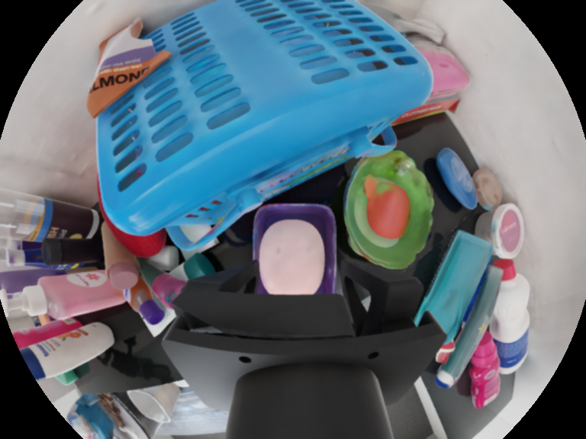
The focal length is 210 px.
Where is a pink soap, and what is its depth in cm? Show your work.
Location: (286, 258)
Edges: (259, 256), (324, 256)
Apparent size = 324 - 259 = 65 px
True size ≈ 6.2 cm
Distance from the camera = focal length × true size / apparent size = 210 × 6.2 / 65 = 20.0 cm
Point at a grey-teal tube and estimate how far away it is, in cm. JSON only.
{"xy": [464, 355], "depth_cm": 17.5}
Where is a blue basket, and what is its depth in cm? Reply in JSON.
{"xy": [224, 155], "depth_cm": 7.3}
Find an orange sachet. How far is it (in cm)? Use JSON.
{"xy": [121, 68], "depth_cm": 6.7}
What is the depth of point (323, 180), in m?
0.233
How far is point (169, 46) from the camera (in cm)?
7.8
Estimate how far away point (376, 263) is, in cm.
18.7
